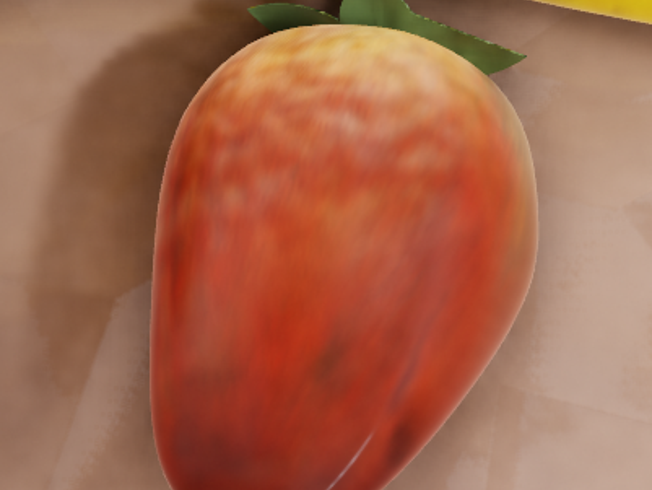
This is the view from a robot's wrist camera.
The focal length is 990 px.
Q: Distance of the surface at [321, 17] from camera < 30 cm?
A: yep
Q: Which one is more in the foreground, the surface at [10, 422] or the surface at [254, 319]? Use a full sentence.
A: In the depth comparison of the surface at [10, 422] and the surface at [254, 319], the closer one is the surface at [254, 319].
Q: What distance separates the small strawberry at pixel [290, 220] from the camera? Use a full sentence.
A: The image puts the small strawberry at pixel [290, 220] at a depth of 12.0 cm.
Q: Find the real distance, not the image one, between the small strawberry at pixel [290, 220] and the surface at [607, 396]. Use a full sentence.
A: Measured point to point, the small strawberry at pixel [290, 220] and the surface at [607, 396] are 6.1 cm apart.
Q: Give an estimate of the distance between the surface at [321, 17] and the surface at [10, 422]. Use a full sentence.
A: The direct distance between the surface at [321, 17] and the surface at [10, 422] works out to 7.6 cm.
